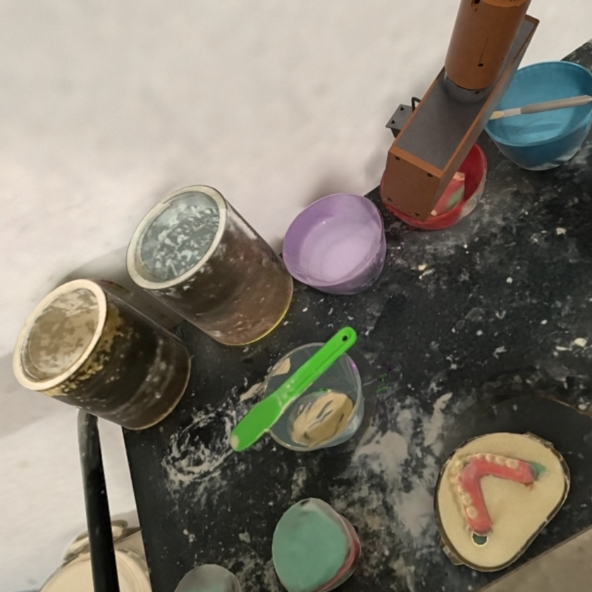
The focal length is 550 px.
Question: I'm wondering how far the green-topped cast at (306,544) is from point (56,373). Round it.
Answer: 35 cm

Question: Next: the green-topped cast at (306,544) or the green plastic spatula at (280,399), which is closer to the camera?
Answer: the green-topped cast

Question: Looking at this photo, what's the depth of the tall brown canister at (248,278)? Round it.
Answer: 56 cm

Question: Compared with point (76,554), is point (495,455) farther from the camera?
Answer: no

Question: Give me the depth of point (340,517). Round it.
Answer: 44 cm

